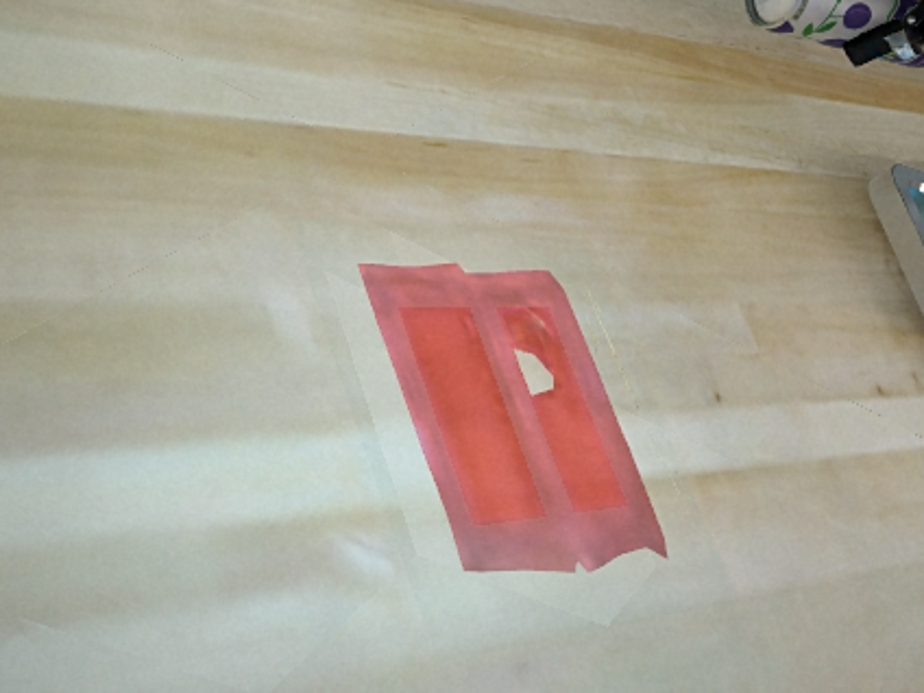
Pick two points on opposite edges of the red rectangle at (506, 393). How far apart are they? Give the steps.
Actual span ~ 21.4 cm
Edge pixels: (449, 224), (588, 631)
Span in the image = sqrt((588 - 449)**2 + (631 - 224)**2) = 430 px
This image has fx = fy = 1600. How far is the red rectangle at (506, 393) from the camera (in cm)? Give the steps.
Distance = focal length * actual span / span in the image = 1600 * 21.4 / 430 = 79.6 cm
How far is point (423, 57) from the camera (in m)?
0.87
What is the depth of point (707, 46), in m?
1.07
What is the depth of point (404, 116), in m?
0.84
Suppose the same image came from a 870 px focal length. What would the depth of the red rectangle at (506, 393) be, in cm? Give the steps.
Distance = focal length * actual span / span in the image = 870 * 21.4 / 430 = 43.3 cm
